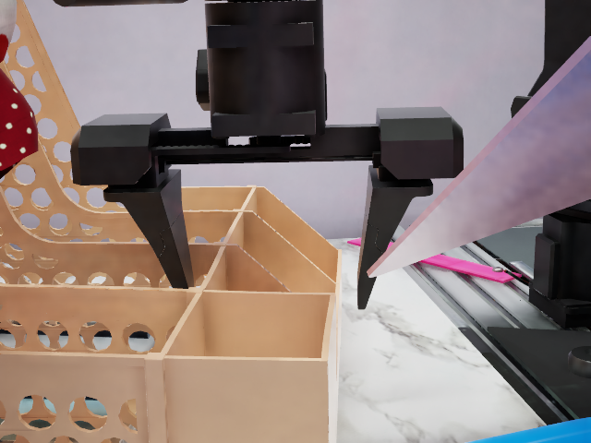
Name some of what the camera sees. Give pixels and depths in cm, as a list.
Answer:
- pink clipboard [553, 121]: 24.1 cm
- flat pink strip [450, 265]: 77.6 cm

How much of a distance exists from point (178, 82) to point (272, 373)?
558 millimetres

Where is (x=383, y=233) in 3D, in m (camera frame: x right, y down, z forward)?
(0.043, 0.006, 0.444)

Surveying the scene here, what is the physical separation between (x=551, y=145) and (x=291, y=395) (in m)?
0.139

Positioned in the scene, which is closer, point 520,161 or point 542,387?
point 520,161

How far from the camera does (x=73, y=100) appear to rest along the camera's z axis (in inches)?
33.34

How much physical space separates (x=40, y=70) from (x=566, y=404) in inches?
16.31

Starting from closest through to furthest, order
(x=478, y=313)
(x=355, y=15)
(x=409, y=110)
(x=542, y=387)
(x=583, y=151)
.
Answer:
(x=583, y=151), (x=409, y=110), (x=542, y=387), (x=478, y=313), (x=355, y=15)

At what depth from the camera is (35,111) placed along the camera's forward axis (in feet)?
2.766

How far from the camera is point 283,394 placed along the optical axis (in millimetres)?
345

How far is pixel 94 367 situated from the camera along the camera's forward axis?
347mm

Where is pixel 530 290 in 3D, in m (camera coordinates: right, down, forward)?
(0.173, 0.051, 0.674)

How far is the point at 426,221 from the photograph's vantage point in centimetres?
31.1

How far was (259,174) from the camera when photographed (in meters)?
0.894

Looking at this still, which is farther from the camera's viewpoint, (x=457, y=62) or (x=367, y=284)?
(x=457, y=62)

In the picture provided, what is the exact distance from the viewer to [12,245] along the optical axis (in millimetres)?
868

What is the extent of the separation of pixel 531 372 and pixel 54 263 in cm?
30.7

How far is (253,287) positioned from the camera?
0.506m
